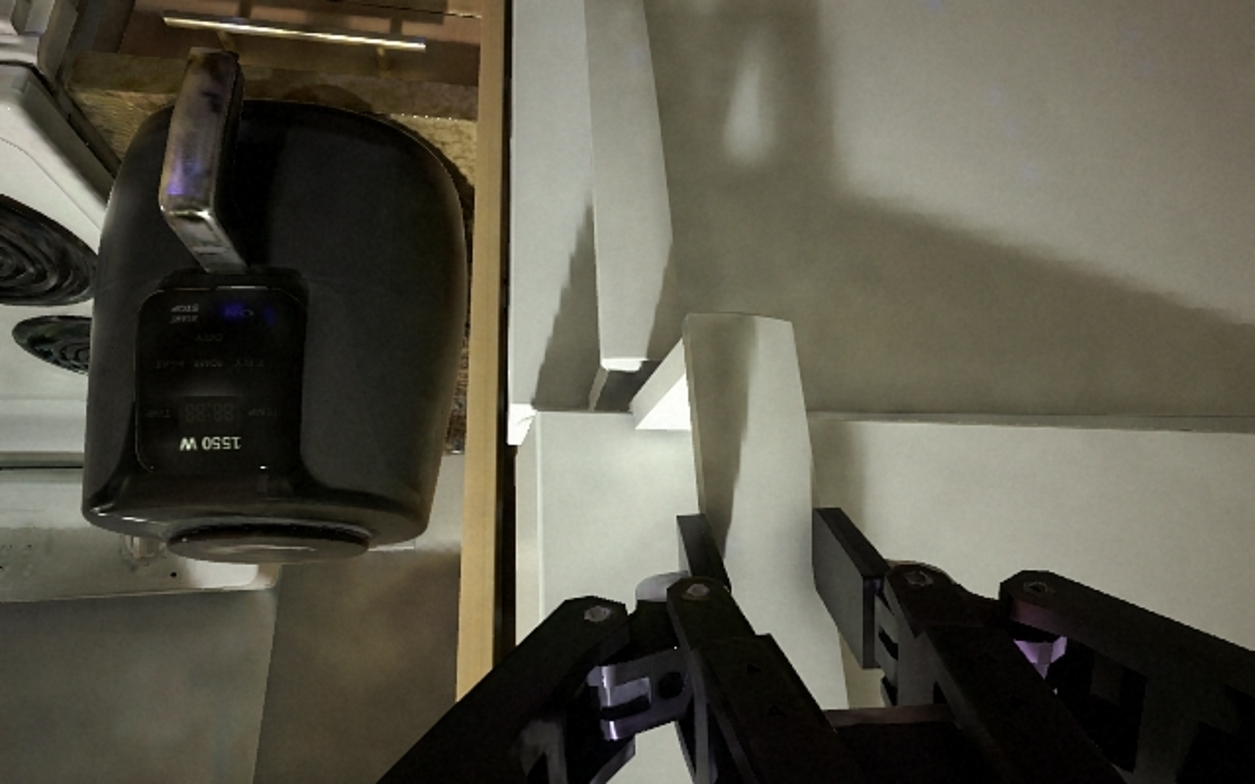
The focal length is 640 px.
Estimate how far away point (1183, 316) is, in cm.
41.4
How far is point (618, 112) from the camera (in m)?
0.301
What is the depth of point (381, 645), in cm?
95.8
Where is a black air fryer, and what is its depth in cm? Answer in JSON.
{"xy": [222, 402], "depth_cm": 40.7}
